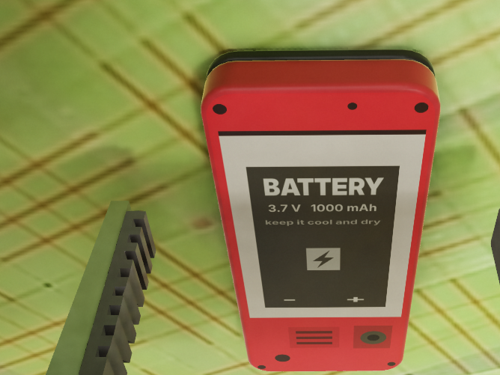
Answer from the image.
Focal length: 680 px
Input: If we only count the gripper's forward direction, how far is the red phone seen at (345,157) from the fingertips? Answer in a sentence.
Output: Along where the gripper points, the separation between its tips and the red phone seen at (345,157) is 0.9 centimetres.
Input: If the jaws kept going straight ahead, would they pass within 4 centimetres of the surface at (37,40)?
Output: no
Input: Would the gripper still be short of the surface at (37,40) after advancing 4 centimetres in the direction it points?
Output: no
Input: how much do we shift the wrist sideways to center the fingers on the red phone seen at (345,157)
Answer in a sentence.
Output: The left/right gap between the gripper fingers and the red phone seen at (345,157) measures 0.5 centimetres to the right.
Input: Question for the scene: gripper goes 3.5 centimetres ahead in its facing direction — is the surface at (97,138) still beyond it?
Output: no
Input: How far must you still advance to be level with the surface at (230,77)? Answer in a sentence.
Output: The axial distance from the jaws to the surface at (230,77) is 1.1 centimetres.
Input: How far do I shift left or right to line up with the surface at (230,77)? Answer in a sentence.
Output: The left/right displacement of the surface at (230,77) relative to the tool tip is 1.7 centimetres to the left.
